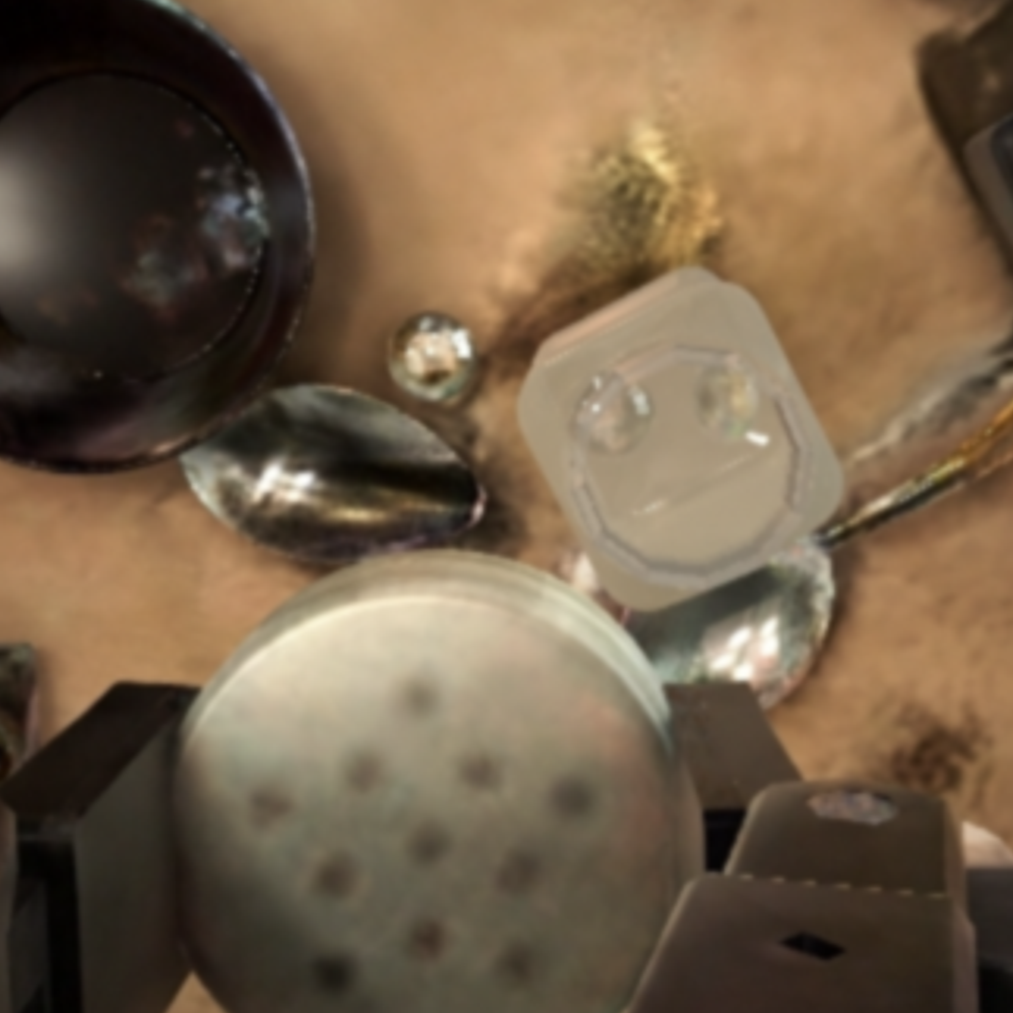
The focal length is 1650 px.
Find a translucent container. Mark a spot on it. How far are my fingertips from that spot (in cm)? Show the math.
Where the fingertips would meet: at (435, 793), depth ~ 13.7 cm
Translucent container: at (691, 459), depth ~ 24.7 cm
Forward = object depth - fingertip depth = 24.7 - 13.7 = 11.0 cm
Right of the fingertips ~ 3.1 cm
Down from the fingertips ~ -3.6 cm
Distance = sqrt(forward**2 + right**2 + down**2) = sqrt(11.0**2 + 3.1**2 + (-3.6)**2) = 12.0 cm
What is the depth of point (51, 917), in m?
0.098
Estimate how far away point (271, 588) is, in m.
0.350
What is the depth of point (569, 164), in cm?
33.2
